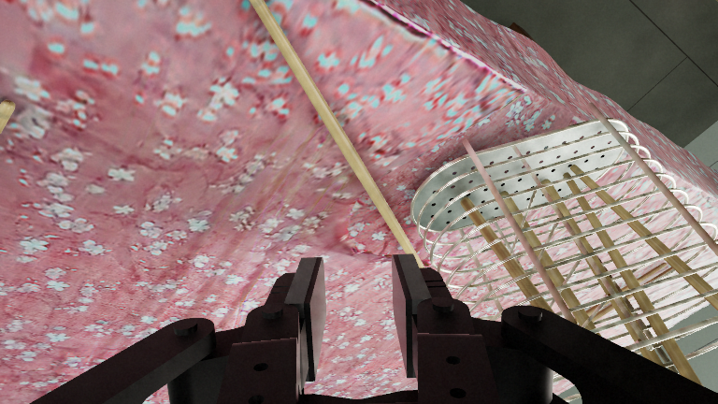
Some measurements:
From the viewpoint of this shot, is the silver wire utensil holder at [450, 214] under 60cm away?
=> Yes
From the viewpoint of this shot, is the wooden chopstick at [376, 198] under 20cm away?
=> No
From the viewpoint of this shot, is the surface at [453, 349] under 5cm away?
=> No
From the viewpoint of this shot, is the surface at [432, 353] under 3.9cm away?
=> No
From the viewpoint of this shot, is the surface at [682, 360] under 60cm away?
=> Yes
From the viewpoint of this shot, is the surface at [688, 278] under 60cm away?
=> Yes
